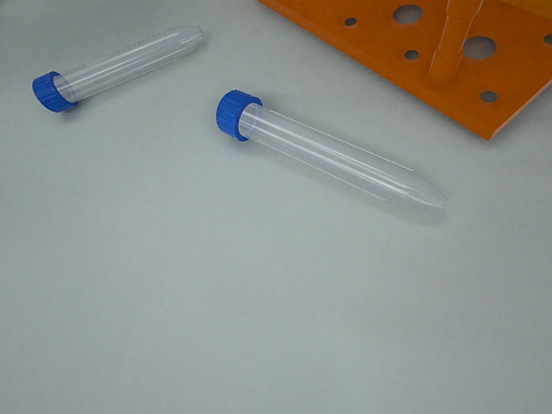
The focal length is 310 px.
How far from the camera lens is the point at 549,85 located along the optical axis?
12.6 centimetres

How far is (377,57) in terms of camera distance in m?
0.143

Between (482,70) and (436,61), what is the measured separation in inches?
0.94

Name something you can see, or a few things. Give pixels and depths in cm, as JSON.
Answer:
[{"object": "blue capped tube", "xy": [394, 190], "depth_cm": 11.3}]

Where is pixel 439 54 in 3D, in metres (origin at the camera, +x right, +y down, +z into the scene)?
(0.062, -0.058, 0.118)

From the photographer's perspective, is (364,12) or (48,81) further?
(48,81)

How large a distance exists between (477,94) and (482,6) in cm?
5.0

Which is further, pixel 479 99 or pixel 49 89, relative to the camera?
pixel 49 89

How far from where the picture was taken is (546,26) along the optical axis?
0.129 meters

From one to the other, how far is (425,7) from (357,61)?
0.040 m

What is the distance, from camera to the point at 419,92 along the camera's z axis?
0.443ft

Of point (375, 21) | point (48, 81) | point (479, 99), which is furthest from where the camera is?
point (48, 81)

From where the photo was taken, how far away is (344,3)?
162 millimetres

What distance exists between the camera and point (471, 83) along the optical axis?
12.6cm

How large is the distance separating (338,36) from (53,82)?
16.3cm

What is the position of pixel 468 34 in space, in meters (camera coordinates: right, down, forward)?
(0.086, -0.077, 0.138)

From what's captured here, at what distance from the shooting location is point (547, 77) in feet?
0.393

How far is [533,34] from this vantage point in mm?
129
